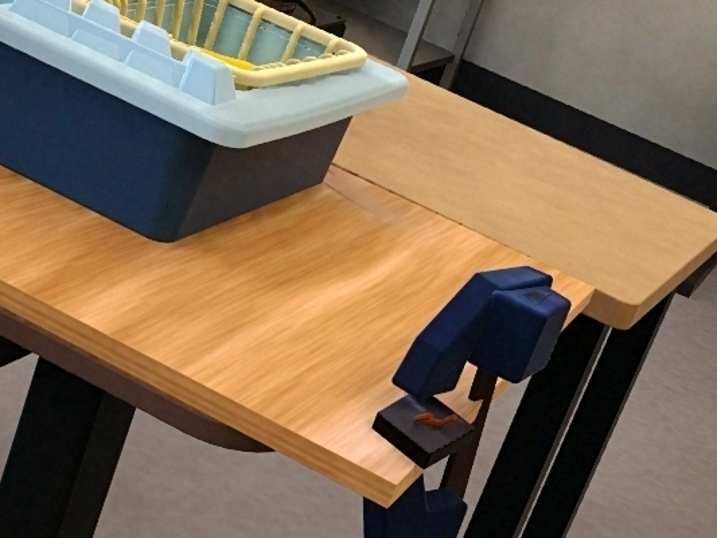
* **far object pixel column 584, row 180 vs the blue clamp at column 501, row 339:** pixel column 584, row 180
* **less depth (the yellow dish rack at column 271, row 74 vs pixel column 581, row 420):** the yellow dish rack at column 271, row 74
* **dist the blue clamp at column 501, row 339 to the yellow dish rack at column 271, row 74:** 0.230 m
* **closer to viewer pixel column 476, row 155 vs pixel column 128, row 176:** pixel column 128, row 176
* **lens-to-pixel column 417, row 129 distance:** 1.424 m
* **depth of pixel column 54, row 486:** 0.933 m
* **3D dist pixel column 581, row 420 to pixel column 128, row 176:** 0.777 m
